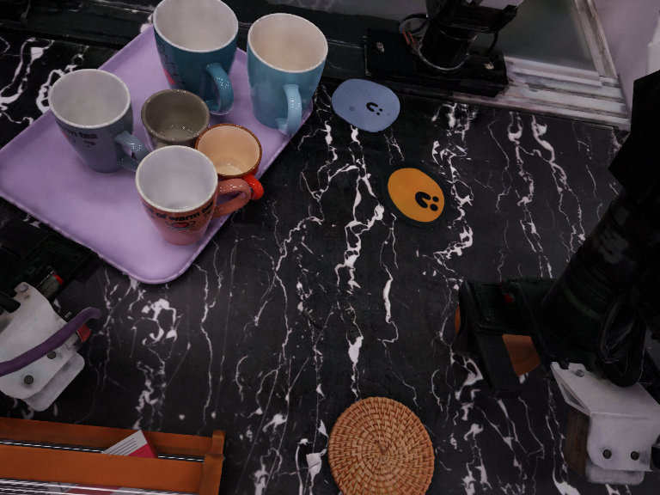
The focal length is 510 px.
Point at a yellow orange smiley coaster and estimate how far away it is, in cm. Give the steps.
Pixel: (419, 200)
Opposite edges: (383, 173), (446, 216)
Span in pixels = √((446 − 383)² + (216 − 173)²) = 76 px
Real span ≈ 8.9 cm
Depth = focal length × real span / span in pixels = 510 × 8.9 / 76 = 59.7 cm
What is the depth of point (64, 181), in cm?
51.7
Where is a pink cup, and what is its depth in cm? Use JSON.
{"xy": [169, 202], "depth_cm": 51.6}
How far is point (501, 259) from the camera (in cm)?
58.9
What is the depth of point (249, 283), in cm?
51.4
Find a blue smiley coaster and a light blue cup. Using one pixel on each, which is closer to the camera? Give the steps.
Blue smiley coaster: pixel (358, 95), depth ≈ 65.2 cm
Light blue cup: pixel (274, 96), depth ≈ 53.6 cm
Depths: 53.6 < 65.2
Closer: light blue cup
